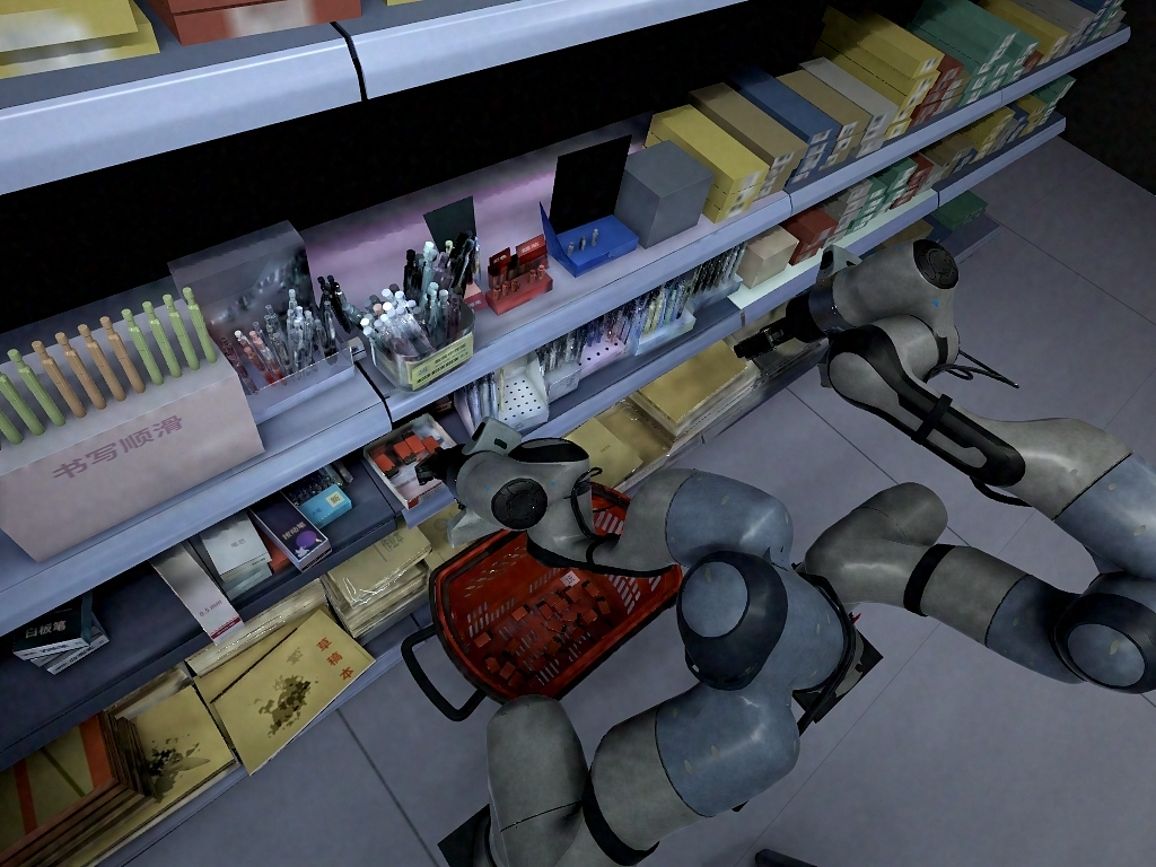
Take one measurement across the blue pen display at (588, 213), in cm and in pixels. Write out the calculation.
Actual span: about 18.0 cm
Edges: (584, 149), (592, 269)
Span in pixels = sqrt((592 - 584)^2 + (269 - 149)^2) = 120 px
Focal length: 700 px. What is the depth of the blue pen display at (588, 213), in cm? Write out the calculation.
Depth = focal length * actual span / span in pixels = 700 * 18.0 / 120 = 105.0 cm
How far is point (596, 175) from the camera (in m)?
1.073
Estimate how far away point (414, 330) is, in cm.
85.9
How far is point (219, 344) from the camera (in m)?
0.834
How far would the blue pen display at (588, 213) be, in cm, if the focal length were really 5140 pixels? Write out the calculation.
Depth = focal length * actual span / span in pixels = 5140 * 18.0 / 120 = 771.0 cm
